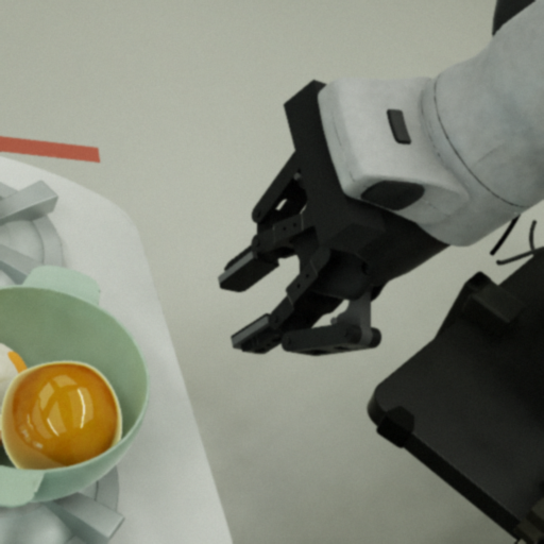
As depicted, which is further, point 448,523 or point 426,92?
point 448,523

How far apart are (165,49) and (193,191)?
0.419 meters

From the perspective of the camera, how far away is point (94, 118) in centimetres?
239.9

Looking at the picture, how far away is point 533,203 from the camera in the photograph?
0.707 metres

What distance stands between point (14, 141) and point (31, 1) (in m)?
0.438

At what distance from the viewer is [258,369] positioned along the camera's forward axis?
2.079 meters

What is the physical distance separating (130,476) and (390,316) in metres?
1.553

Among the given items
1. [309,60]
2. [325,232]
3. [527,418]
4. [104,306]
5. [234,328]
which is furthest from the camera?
[309,60]

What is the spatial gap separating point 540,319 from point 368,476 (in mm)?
873

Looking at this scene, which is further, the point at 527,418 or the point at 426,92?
the point at 527,418

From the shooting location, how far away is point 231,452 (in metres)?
1.943

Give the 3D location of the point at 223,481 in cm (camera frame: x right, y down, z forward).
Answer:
(-6.9, 30.0, 190.0)

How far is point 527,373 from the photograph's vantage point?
1.107 meters

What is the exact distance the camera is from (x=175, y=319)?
2.102 m

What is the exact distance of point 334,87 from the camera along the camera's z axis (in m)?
0.690

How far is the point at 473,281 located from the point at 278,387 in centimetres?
95.9

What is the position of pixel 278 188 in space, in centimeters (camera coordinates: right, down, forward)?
(0.4, -5.2, 82.2)

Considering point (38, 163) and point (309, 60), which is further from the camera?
point (309, 60)

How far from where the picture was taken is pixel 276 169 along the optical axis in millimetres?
2457

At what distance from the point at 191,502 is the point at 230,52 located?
2.030 metres

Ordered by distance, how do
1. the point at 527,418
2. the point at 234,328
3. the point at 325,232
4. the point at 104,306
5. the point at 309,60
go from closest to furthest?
the point at 325,232
the point at 104,306
the point at 527,418
the point at 234,328
the point at 309,60

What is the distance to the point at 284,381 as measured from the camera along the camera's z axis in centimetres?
207.7

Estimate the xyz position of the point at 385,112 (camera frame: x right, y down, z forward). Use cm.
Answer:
(5.9, -8.3, 69.0)
